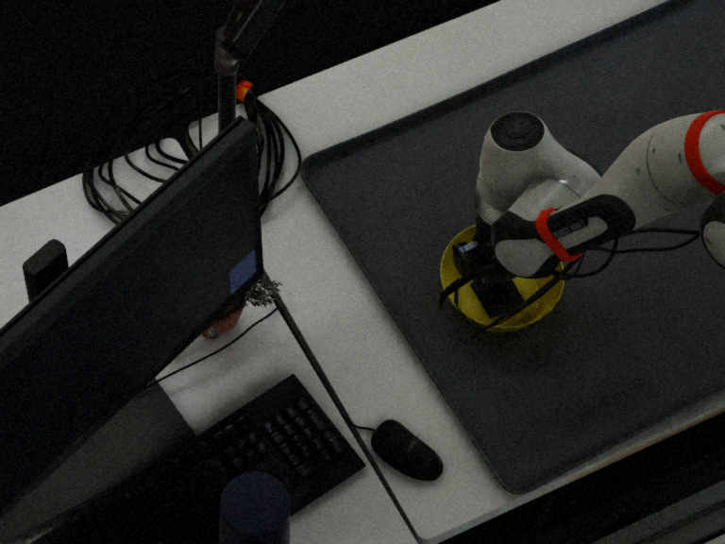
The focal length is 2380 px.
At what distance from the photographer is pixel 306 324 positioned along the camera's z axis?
340.5 cm

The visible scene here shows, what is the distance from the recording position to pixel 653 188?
2.898 metres

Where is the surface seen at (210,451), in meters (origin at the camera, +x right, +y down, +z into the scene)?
(-0.208, 0.245, 3.252)

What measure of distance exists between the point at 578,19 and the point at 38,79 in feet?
4.060

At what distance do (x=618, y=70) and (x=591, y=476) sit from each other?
81.3 cm

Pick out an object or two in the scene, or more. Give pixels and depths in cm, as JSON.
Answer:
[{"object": "coiled black cable", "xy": [183, 96], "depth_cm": 356.8}, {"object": "black computer mouse", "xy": [397, 455], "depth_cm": 327.4}]

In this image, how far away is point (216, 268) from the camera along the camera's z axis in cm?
315.2

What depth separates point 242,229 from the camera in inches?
123.80

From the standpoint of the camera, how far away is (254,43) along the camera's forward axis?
10.116ft

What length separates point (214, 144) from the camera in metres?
2.981

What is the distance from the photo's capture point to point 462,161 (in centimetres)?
355.6

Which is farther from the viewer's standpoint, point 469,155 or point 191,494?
point 469,155

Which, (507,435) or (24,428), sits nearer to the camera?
(24,428)

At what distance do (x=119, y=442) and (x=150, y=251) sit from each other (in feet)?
1.328

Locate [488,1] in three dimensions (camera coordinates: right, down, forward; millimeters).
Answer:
(245, -527, 4642)

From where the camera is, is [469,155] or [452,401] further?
[469,155]

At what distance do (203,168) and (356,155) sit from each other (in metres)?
0.625

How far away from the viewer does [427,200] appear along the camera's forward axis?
3.518m
